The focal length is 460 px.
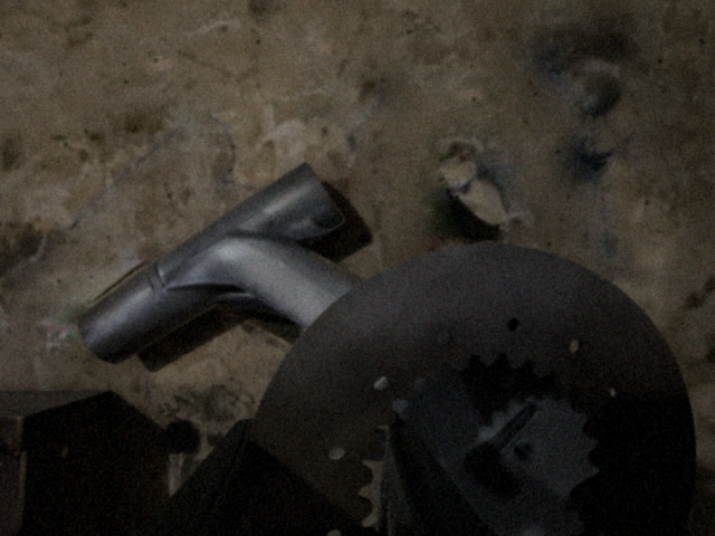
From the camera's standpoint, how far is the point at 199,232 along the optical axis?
1.109 ft

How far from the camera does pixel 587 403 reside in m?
0.096

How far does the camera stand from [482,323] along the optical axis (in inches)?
3.64

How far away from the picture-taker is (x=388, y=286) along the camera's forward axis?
90mm

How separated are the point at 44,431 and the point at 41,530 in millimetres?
63

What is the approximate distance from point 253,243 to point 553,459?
0.239 m

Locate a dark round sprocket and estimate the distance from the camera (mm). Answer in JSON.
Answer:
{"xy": [317, 396], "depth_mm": 88}

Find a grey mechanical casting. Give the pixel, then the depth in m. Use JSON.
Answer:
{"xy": [282, 271], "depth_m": 0.313}

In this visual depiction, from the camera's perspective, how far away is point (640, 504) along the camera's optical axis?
9.8cm

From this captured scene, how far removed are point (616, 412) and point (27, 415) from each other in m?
0.325

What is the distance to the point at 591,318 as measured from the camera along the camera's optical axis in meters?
0.096

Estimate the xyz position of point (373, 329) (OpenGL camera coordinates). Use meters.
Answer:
(0.003, -0.012, -0.089)

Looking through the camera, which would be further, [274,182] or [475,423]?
[274,182]

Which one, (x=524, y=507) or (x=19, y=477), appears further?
(x=19, y=477)

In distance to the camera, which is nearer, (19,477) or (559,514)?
(559,514)

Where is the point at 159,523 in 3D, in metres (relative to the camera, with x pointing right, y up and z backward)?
(-0.026, -0.034, -0.061)

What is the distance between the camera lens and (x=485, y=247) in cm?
9.3

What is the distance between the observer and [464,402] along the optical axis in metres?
0.135

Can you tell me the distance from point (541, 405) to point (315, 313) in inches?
7.36
